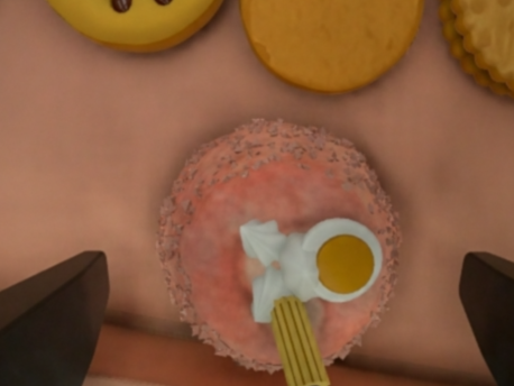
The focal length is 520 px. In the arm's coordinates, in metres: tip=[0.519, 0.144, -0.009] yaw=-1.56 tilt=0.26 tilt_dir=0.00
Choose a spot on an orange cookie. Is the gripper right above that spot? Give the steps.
Orange cookie: at (310, 7)
Going straight down, the gripper lands at: (277, 253)
Error right in the picture ≈ 0.007 m
Error up in the picture ≈ 0.058 m
Picture right, in the arm's axes = (cos(yaw), sin(yaw)) = (cos(-1.56), sin(-1.56)) = (0.011, -1.000)
Picture up, in the arm's axes = (-sin(yaw), cos(yaw)) = (1.000, 0.011)
Move = error right * picture right + error up * picture up = 0.007 * (0.011, -1.000) + 0.058 * (1.000, 0.011) = (0.058, -0.006) m
New position = tip + move = (0.519, 0.144) + (0.058, -0.006) = (0.577, 0.138) m
Length of the move = sqrt(0.058^2 + (-0.006)^2) = 0.058 m
Lined up (within 0.02 m)? 0.058 >= 0.02, so no
